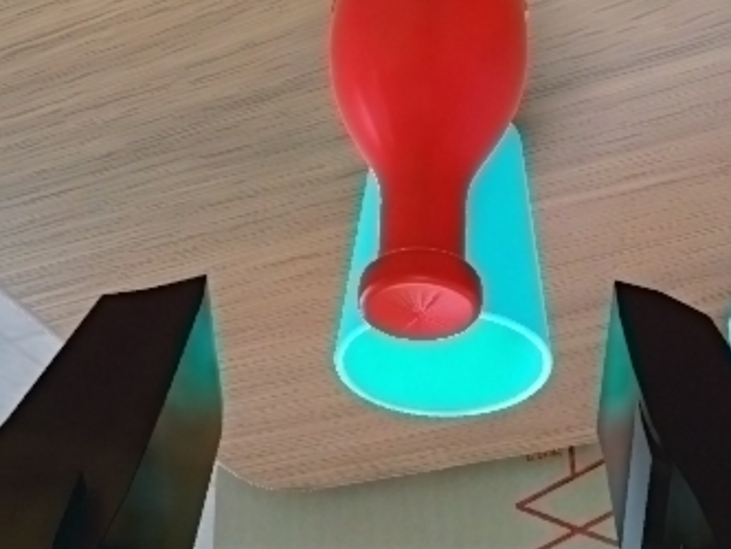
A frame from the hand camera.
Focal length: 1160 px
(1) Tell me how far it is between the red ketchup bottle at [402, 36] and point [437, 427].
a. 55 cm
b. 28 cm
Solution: b
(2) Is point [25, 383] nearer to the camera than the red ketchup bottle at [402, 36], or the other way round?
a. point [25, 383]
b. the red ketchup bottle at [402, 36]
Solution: b
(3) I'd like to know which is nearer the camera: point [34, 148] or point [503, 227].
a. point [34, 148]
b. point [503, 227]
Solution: b
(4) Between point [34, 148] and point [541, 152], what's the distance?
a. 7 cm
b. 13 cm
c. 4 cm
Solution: b
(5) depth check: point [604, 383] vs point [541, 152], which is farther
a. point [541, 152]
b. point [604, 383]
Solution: a
